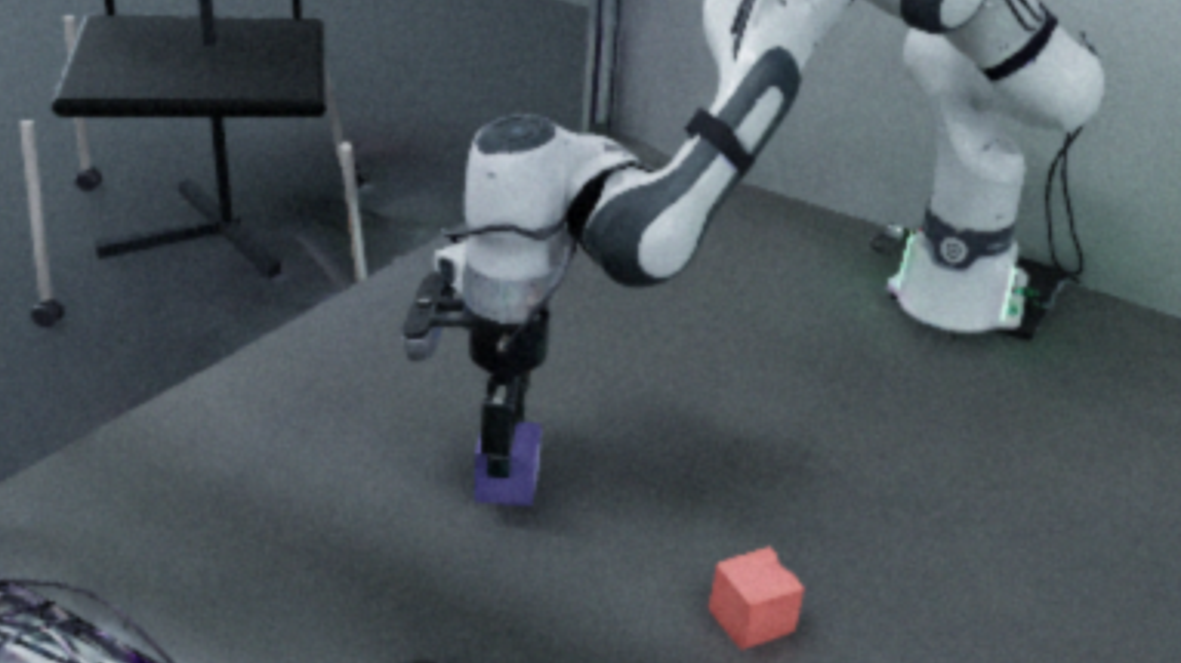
<question>Find the distance between the red block located at (760, 593) and the camera. Roughly is fine.</question>
<answer>around 4 feet</answer>
